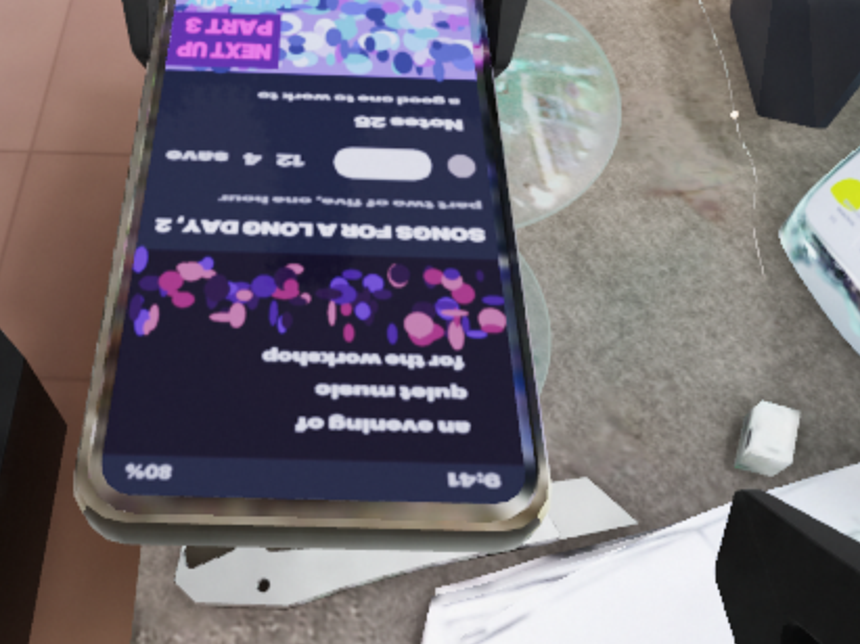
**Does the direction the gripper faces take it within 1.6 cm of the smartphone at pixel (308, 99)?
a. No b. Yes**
a

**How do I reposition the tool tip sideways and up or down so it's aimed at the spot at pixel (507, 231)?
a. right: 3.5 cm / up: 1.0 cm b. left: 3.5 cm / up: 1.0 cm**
a

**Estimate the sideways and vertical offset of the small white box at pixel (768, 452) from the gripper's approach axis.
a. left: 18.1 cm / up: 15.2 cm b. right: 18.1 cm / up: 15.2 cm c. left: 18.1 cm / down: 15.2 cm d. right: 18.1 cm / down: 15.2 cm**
d

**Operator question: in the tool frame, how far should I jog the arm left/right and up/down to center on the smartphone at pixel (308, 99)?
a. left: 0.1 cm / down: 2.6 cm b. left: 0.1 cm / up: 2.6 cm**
b

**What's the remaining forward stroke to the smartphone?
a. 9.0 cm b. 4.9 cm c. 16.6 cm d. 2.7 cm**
a

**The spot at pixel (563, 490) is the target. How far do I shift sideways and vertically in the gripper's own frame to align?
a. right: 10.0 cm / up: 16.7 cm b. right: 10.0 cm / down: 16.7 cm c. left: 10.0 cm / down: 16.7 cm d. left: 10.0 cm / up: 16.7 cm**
b

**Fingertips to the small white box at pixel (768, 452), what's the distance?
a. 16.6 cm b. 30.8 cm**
b

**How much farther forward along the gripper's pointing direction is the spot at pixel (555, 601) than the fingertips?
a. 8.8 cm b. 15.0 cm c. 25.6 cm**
b

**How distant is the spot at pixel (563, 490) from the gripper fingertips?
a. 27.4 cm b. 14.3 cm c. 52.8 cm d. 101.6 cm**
a

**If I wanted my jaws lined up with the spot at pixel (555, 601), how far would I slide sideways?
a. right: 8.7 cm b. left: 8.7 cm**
a

